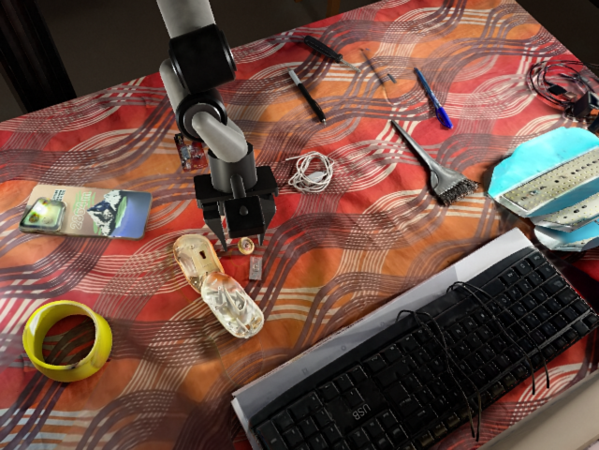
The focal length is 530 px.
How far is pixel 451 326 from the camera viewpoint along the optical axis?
2.229ft

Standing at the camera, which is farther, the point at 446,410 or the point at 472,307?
the point at 472,307

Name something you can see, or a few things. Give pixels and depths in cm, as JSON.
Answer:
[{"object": "yellow ring", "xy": [33, 344], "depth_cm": 65.3}, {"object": "white mouse shell", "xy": [249, 316], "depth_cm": 70.1}, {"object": "cream mouse shell", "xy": [196, 254], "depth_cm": 74.8}, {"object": "black usb cable", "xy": [561, 90], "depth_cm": 95.7}, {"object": "blue white panel", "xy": [560, 156], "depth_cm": 87.9}, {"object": "red circuit board", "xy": [185, 150], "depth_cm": 83.3}]

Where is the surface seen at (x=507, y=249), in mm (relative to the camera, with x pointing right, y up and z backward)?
(296, -35, -757)

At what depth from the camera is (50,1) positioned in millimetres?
2076

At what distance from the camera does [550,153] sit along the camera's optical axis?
0.877 m

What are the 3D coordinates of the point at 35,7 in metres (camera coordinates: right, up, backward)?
(-0.451, 0.370, -0.910)

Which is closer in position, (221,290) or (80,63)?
(221,290)

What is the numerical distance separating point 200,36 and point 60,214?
35.3 cm

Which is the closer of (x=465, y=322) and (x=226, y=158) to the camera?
(x=226, y=158)

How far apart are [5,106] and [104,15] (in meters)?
0.538

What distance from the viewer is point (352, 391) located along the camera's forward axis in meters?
0.623

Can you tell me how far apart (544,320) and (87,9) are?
202.9cm

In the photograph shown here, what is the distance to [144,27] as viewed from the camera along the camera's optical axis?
6.684 ft

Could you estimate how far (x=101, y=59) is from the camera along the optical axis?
193.9 centimetres

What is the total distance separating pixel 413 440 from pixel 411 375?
7.2cm

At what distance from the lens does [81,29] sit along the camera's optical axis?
2.010 metres

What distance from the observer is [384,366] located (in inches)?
25.21
